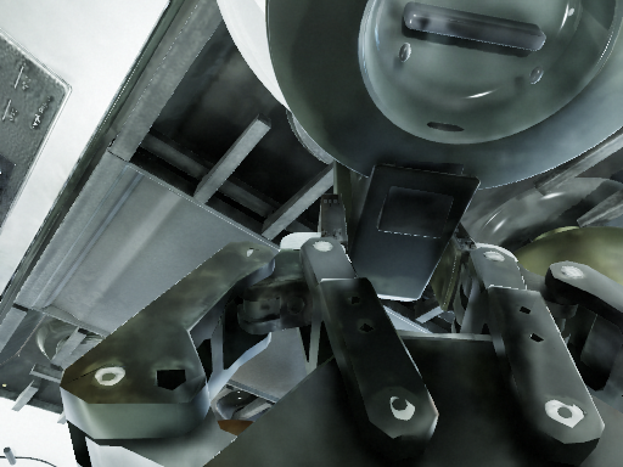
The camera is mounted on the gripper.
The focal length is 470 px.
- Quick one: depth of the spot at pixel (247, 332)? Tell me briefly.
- The distance from the camera to the spot at pixel (247, 332) is 126 millimeters.
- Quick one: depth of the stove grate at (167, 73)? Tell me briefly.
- The distance from the camera to the stove grate at (167, 73) is 273 millimeters.
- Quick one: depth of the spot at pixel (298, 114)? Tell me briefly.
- The distance from the camera to the spot at pixel (298, 114) is 112 millimeters.
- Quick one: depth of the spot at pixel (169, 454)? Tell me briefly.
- The distance from the camera to the spot at pixel (169, 454) is 76 millimeters.
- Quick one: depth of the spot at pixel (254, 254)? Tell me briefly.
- The distance from the camera to the spot at pixel (254, 254) is 118 millimeters.
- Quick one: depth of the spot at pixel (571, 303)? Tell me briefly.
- The distance from the camera to the spot at pixel (571, 303) is 120 millimeters.
